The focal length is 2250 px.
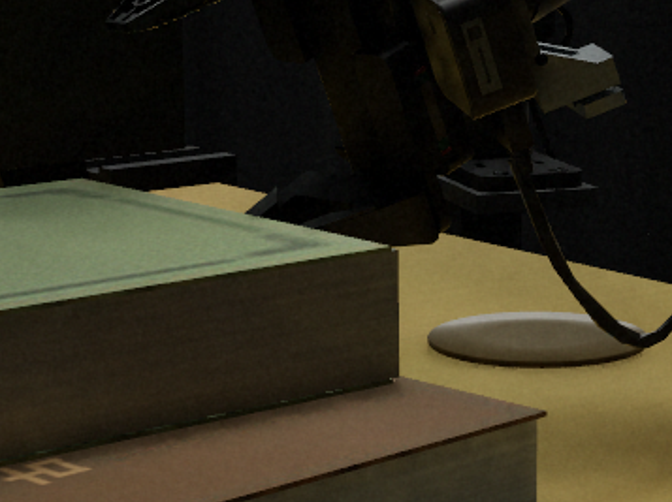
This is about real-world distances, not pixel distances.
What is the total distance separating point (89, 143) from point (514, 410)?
26.3cm

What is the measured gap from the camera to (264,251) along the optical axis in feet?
2.087

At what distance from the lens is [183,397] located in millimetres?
604

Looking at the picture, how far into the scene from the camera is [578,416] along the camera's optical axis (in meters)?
0.918

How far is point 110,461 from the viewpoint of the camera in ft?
1.884

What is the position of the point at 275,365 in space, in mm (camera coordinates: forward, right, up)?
(622, -17, -32)

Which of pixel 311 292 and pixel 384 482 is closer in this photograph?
pixel 384 482

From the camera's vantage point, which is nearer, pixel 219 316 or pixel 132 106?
pixel 219 316

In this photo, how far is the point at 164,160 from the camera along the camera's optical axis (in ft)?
4.940

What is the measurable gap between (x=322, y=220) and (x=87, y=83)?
0.104 metres

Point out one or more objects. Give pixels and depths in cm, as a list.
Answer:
- coaster (482, 345): 102.7 cm
- green book (138, 352): 59.3 cm

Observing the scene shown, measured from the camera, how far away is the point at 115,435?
0.592m

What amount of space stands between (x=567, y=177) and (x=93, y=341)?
843mm

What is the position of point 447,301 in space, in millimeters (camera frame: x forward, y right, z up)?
(1139, 56, -26)

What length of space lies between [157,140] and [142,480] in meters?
0.302

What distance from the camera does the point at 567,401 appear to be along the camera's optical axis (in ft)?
3.090

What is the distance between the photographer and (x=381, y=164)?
820 mm
